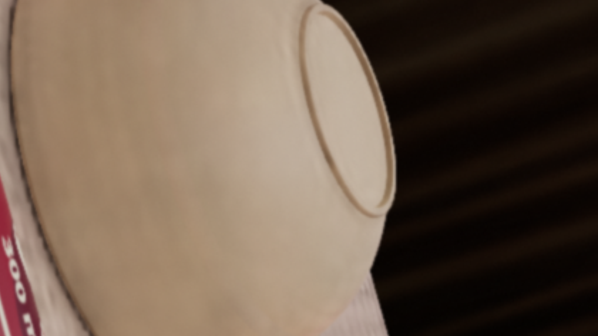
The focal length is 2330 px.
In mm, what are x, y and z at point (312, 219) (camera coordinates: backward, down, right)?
(-518, 12, 3)

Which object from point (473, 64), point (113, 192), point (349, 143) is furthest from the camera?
point (473, 64)

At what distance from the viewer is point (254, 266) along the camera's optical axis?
512 mm

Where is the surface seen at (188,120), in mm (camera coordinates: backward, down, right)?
(-504, -10, -24)

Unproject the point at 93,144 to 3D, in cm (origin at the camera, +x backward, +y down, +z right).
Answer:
(-50.4, -0.5, -4.4)

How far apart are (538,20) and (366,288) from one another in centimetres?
44.7

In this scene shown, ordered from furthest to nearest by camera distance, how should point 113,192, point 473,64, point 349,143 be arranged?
point 473,64, point 349,143, point 113,192

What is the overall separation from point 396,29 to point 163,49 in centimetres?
66.0

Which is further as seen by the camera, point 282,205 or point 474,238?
point 474,238

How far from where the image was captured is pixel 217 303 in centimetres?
51.5

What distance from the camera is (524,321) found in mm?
1164

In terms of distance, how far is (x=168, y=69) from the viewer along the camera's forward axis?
0.507 meters

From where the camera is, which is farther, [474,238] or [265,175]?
[474,238]

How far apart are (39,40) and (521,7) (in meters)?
0.645

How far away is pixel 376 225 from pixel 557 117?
0.605m

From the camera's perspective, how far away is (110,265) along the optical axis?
50.7 centimetres

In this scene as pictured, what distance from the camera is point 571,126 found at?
113.4 cm

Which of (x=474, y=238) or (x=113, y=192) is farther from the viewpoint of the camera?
(x=474, y=238)

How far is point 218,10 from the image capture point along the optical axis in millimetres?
517

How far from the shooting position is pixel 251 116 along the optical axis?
50.8 cm

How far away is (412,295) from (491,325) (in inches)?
1.76

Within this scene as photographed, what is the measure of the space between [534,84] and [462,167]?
0.057 m

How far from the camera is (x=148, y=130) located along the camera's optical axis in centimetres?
50.3
